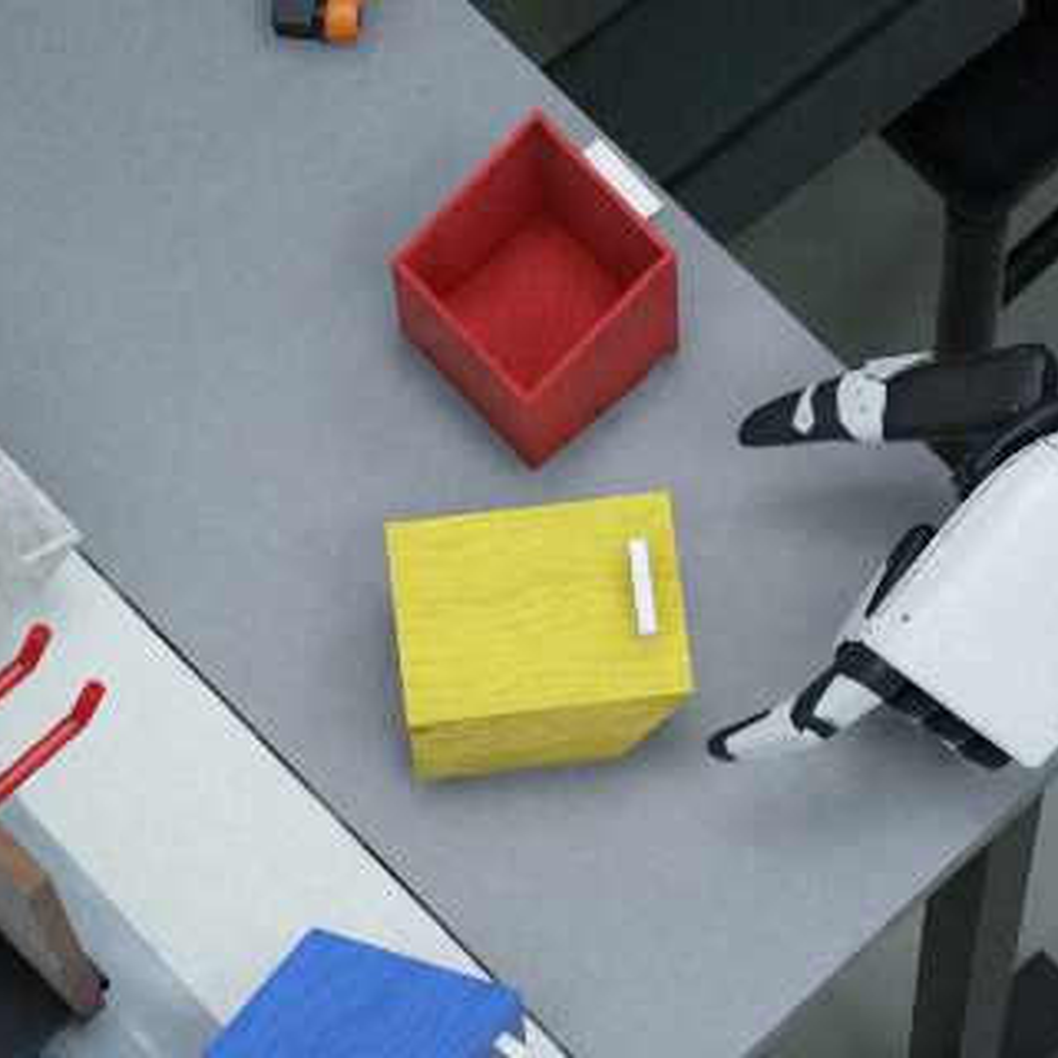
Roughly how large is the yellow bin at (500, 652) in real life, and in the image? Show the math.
True span ≈ 9.7 cm
Edges: (400, 652), (683, 619)
Span in the image = √((683 − 400)² + (652 − 619)²) = 285 px
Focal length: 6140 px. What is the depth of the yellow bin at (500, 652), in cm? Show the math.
Depth = focal length × true span ÷ span in the image = 6140 × 9.7 ÷ 285 = 209.0 cm
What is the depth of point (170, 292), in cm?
220.8
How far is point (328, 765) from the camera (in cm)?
215.0
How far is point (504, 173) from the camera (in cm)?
213.6
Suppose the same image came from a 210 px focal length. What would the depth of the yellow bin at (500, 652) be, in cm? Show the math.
Depth = focal length × true span ÷ span in the image = 210 × 9.7 ÷ 285 = 7.1 cm
